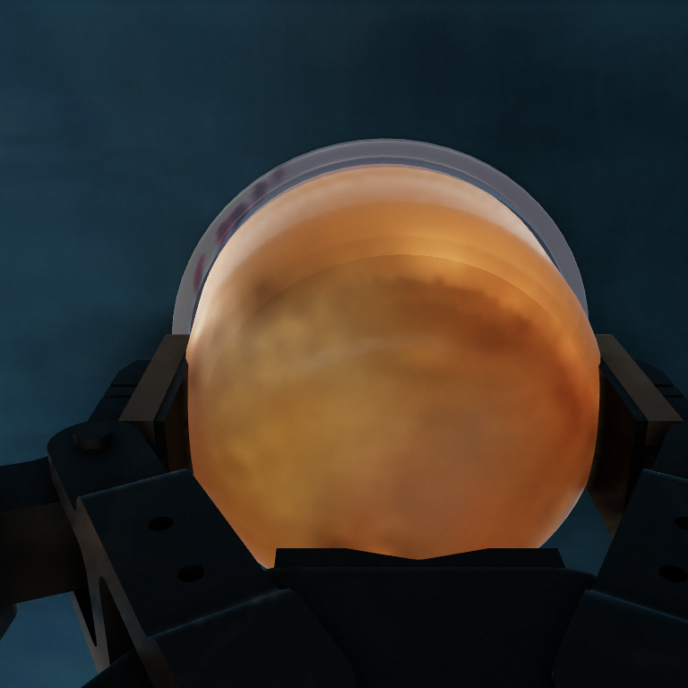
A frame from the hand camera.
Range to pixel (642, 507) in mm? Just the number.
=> 84
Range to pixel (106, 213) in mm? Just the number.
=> 160
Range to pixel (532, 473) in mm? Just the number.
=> 127
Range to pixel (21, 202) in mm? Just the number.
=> 159
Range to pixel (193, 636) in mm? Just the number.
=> 63
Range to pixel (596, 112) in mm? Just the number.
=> 154
